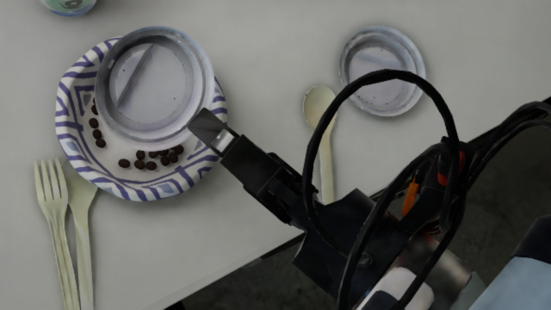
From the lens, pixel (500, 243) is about 1.765 meters away.
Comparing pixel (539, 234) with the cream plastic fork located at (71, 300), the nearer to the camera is pixel (539, 234).
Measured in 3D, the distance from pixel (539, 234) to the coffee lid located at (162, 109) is 0.294 meters.
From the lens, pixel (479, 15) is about 0.822 meters away.
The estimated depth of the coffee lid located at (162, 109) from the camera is 0.581 meters.
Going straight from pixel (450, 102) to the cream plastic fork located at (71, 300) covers 0.425 meters.
